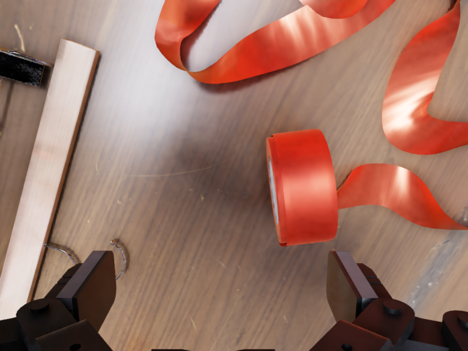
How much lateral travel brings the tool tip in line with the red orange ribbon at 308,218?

0.056 m right

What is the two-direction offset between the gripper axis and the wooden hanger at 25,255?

0.178 m left; 0.078 m down

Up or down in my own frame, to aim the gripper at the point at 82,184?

down

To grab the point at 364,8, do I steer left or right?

right

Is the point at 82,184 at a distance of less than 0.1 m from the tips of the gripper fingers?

no

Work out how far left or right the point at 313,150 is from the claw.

0.060 m right

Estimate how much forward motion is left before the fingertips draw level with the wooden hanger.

0.172 m

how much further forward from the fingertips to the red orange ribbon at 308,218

0.103 m

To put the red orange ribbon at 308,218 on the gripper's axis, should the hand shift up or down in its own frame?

down

